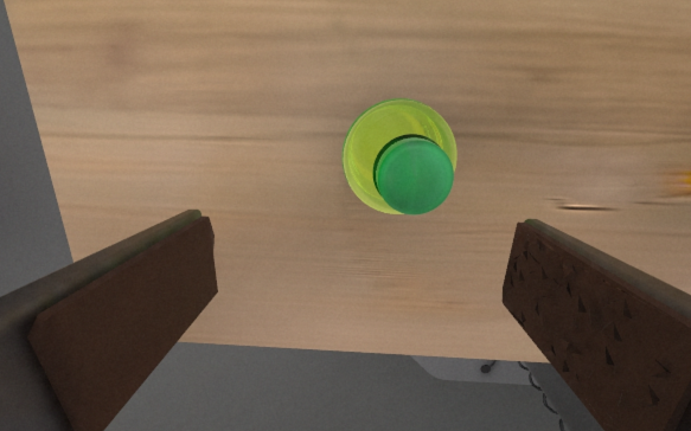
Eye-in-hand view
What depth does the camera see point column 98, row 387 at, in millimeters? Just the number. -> 50
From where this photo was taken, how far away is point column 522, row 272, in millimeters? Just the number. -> 80
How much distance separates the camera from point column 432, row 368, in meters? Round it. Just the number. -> 0.87
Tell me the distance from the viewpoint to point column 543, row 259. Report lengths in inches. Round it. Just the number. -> 3
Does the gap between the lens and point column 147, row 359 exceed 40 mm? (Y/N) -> Y
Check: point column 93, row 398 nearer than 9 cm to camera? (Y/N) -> Y
